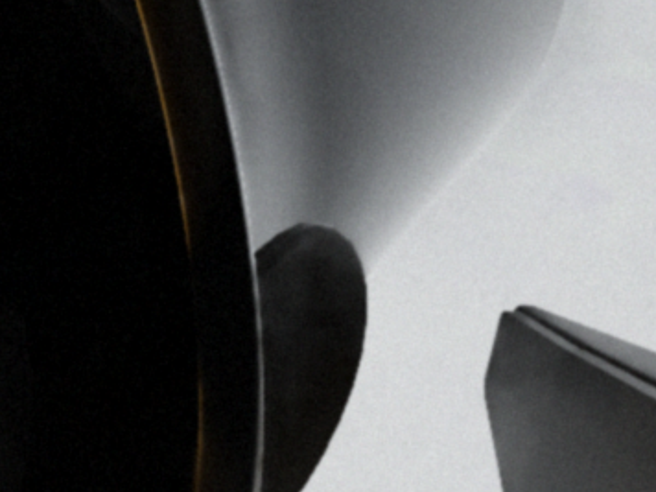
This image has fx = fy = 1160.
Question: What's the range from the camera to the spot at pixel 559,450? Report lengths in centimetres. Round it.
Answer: 9 centimetres

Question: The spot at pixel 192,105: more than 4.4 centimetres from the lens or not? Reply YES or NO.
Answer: YES

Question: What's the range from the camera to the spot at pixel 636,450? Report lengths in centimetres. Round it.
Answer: 7 centimetres

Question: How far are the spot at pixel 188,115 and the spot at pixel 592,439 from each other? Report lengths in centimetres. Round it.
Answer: 3 centimetres

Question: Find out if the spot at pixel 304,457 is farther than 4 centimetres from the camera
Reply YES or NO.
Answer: YES

